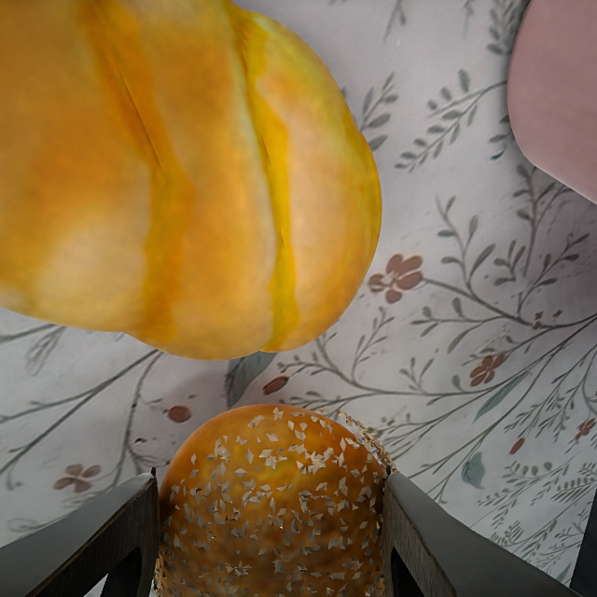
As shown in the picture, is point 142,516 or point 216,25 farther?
point 142,516

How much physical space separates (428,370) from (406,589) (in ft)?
0.38

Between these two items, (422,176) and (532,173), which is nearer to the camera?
(422,176)

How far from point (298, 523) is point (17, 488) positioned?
0.09 metres

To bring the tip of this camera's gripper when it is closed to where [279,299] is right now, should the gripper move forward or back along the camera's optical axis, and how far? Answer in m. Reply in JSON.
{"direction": "back", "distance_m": 0.047}

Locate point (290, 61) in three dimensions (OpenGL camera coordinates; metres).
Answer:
(-0.001, 0.036, -0.105)

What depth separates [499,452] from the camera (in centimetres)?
31.0

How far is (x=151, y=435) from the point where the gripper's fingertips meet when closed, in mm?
54

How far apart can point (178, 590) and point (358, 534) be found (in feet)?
0.14

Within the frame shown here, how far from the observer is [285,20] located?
0.15 metres

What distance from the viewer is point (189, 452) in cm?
15.3

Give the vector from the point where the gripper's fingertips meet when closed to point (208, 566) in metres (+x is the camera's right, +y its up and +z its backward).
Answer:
(-0.013, -0.011, 0.012)

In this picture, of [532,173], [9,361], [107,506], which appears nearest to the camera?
[107,506]

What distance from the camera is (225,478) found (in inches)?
5.65

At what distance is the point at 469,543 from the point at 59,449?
0.12 meters

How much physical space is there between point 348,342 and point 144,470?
0.07 meters

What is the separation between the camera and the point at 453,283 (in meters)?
0.23

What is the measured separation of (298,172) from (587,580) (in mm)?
562

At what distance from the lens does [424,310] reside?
0.23 meters

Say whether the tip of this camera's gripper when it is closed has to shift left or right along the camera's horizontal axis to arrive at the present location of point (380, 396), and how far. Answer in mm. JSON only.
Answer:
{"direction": "right", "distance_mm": 35}

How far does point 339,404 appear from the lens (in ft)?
0.77

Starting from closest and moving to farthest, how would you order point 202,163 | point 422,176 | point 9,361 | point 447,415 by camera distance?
point 202,163
point 9,361
point 422,176
point 447,415

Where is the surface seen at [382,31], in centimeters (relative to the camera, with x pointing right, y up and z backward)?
(2.0, 6.2, -16.1)

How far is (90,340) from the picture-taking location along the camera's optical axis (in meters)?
0.17

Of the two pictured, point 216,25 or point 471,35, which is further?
point 471,35

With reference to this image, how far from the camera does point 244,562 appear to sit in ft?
0.48

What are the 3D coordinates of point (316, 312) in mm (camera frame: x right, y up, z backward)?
(3, -2, -119)
